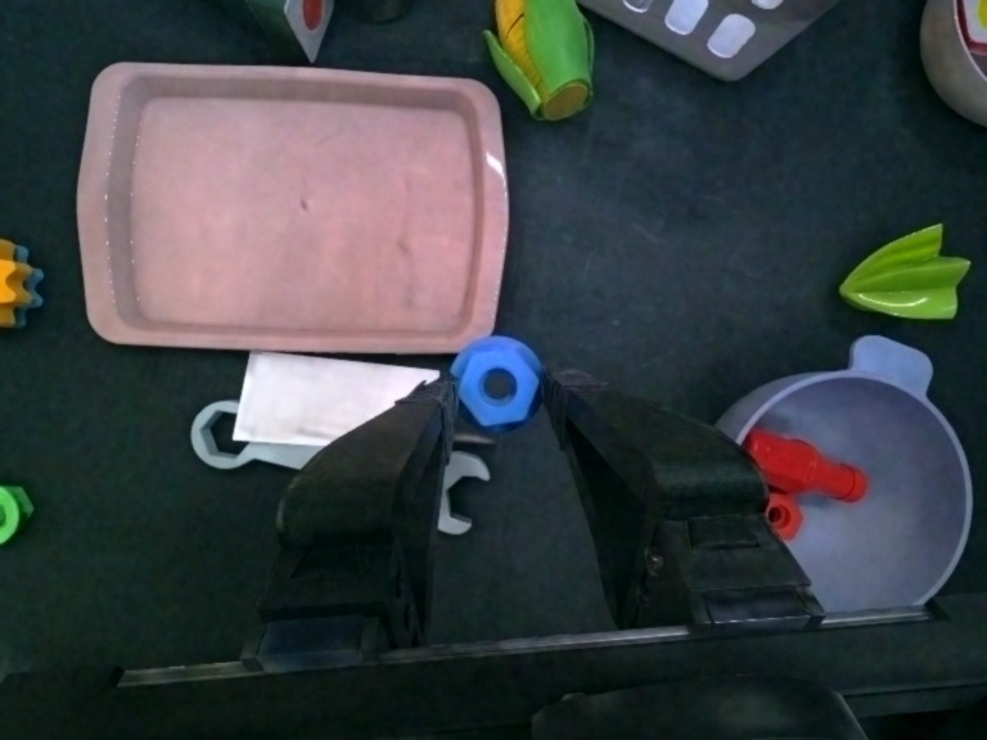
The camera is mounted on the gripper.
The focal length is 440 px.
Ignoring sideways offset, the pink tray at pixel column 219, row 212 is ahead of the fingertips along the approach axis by 0.133 metres.
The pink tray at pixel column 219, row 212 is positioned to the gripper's left.
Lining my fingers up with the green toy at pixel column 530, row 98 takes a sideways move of 0.025 metres right.
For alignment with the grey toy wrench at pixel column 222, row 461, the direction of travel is left.
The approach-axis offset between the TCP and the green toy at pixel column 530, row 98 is 0.140 metres.
